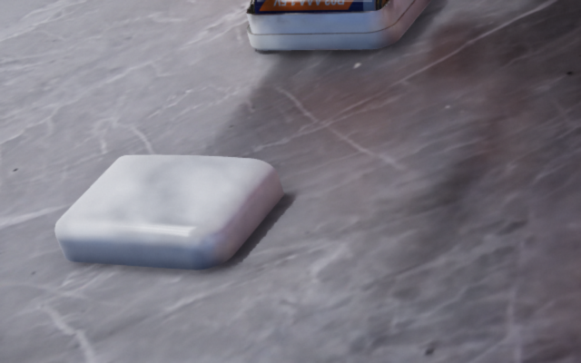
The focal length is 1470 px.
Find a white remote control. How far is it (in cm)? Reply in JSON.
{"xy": [353, 34], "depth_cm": 44.4}
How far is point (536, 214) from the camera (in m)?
0.340
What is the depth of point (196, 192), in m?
0.370
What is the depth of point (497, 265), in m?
0.327
